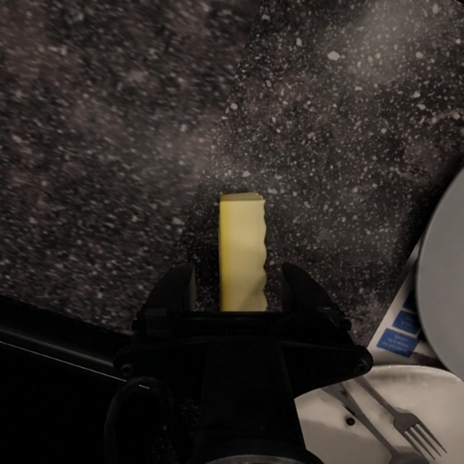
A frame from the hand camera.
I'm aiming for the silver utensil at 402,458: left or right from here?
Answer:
right
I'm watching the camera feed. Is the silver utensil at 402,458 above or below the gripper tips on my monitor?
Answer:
below
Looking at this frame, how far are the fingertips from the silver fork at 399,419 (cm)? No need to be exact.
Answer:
23 cm
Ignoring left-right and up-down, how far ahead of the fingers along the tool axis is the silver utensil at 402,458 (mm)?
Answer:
23 mm
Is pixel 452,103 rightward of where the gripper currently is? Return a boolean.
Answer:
true
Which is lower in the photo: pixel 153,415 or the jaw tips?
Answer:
pixel 153,415
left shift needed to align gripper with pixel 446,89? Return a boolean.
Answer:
false
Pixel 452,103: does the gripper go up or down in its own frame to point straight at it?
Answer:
up
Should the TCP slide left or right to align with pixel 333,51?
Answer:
right
